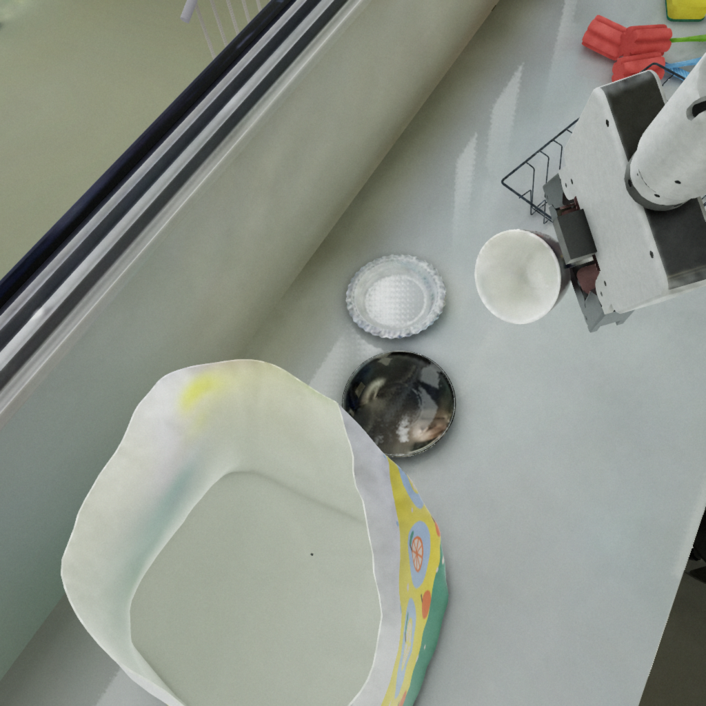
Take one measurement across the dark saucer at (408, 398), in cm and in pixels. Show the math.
True span ≈ 15.7 cm
Edge pixels: (366, 359), (439, 440)
Span in pixels = √((439 − 366)² + (440 − 359)²) = 109 px
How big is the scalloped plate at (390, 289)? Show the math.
True span ≈ 15.1 cm
Edge pixels: (346, 296), (446, 296)
Span in pixels = 446 − 346 = 100 px
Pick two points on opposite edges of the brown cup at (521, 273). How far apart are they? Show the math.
True span ≈ 10.7 cm
Edge pixels: (491, 312), (551, 236)
Span in pixels = √((551 − 491)² + (312 − 236)²) = 97 px
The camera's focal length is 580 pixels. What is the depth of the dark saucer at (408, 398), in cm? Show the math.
Depth = focal length × true span ÷ span in pixels = 580 × 15.7 ÷ 109 = 83.5 cm
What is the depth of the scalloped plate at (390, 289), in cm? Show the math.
Depth = focal length × true span ÷ span in pixels = 580 × 15.1 ÷ 100 = 87.6 cm
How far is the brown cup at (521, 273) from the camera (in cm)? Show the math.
Depth = focal length × true span ÷ span in pixels = 580 × 10.7 ÷ 97 = 64.0 cm
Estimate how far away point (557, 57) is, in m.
1.119
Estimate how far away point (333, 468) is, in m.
0.698
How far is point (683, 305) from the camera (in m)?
0.845
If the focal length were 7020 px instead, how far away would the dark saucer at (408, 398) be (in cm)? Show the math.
Depth = focal length × true span ÷ span in pixels = 7020 × 15.7 ÷ 109 = 1011.1 cm
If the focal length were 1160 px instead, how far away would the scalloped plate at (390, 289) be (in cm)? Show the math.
Depth = focal length × true span ÷ span in pixels = 1160 × 15.1 ÷ 100 = 175.2 cm
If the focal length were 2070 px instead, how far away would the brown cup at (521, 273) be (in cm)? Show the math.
Depth = focal length × true span ÷ span in pixels = 2070 × 10.7 ÷ 97 = 228.3 cm
